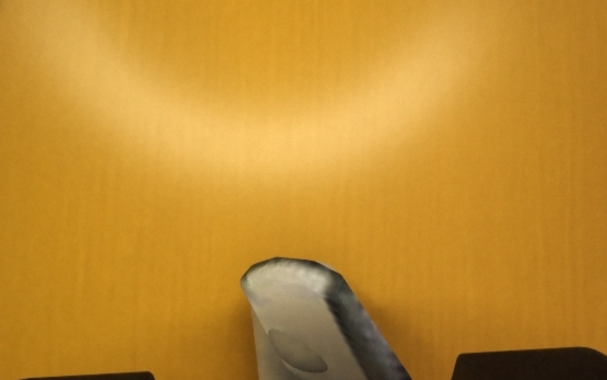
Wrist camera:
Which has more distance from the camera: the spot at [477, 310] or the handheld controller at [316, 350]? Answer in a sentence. The spot at [477, 310] is the farther one.
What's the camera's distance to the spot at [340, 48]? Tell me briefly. Looks like 17.3 cm.
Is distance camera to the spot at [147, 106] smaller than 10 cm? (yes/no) No
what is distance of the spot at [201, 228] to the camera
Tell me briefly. Somewhere near 16.3 cm.
